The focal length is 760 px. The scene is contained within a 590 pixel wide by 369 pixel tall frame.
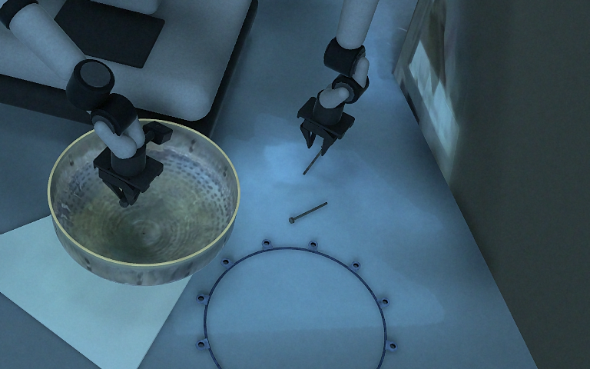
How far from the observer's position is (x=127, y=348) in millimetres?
1288

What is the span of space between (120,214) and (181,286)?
0.188m

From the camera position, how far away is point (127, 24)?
1496mm

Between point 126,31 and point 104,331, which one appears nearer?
point 104,331

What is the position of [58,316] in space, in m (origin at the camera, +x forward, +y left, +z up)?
(1.305, 0.405, -0.225)

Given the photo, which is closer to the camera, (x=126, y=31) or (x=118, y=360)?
(x=118, y=360)

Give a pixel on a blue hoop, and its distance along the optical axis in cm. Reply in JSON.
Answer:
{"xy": [207, 345], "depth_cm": 131.2}

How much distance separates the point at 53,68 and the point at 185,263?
14.69 inches

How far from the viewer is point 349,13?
4.371 feet

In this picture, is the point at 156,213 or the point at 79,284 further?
the point at 156,213

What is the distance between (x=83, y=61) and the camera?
1.176 m

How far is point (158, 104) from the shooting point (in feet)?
4.726

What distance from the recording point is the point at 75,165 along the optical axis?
4.621 feet

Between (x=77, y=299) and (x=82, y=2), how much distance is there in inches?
23.32

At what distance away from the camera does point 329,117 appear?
1491mm

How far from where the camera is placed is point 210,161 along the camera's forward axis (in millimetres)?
1456

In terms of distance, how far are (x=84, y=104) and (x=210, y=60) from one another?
0.357 m

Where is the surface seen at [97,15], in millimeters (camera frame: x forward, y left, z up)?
(1498, 388, 331)
